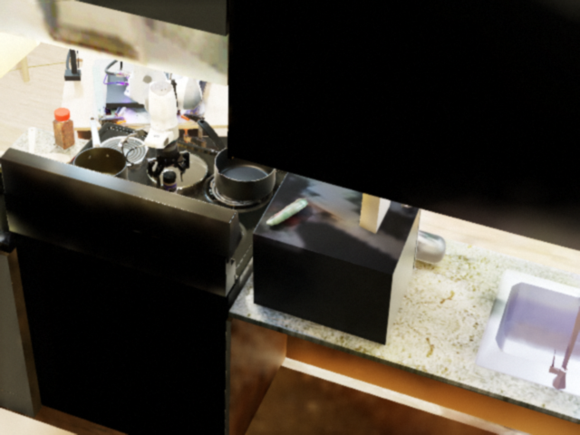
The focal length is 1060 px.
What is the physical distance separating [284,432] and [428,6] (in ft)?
6.34

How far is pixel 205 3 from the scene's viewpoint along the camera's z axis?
254.8cm

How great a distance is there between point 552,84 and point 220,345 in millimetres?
1475

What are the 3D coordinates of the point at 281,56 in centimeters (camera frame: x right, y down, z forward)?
(-2.1, -39.1, 256.6)

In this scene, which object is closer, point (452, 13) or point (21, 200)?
point (452, 13)

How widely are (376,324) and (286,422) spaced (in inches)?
34.92

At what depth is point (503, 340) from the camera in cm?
340.2

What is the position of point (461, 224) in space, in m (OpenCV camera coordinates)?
(0.799, 0.032, 4.914)

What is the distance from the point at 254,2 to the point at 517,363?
4.427 ft

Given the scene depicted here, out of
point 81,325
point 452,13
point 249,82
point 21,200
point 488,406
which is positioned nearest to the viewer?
point 452,13

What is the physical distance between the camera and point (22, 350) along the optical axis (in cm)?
370.2

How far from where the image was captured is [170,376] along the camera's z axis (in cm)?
356.3

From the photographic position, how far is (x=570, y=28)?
2.26 m

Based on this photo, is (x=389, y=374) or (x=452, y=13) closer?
(x=452, y=13)

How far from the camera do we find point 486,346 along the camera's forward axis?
3.15 metres

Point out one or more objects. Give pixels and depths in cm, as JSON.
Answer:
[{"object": "large dark pot", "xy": [239, 171], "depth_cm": 363.5}, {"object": "stove burner coil", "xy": [238, 204], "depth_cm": 350.7}]

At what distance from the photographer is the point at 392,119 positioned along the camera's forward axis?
8.404 feet

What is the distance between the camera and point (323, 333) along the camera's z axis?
124.58 inches
